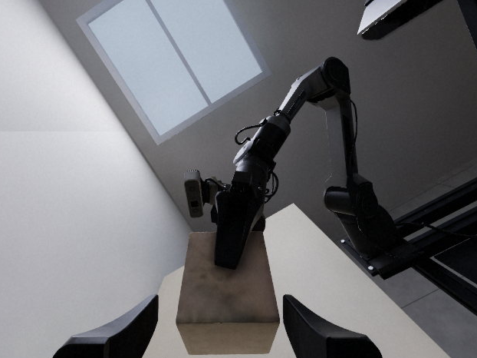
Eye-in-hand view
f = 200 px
- In the robot's wrist image, does the tool tip move up or down to aim at pixel column 269, row 355?
- down
- In the robot's wrist image, does the tool tip move up or down to aim at pixel column 386, row 334?
- down
- Pixel column 269, row 355 is on the left or the right of the end effector?
- right
- how far ahead along the gripper direction is pixel column 269, row 355
- 27.9 centimetres
- How far do I shift left or right to line up with pixel column 386, row 334?
- 28.3 centimetres right
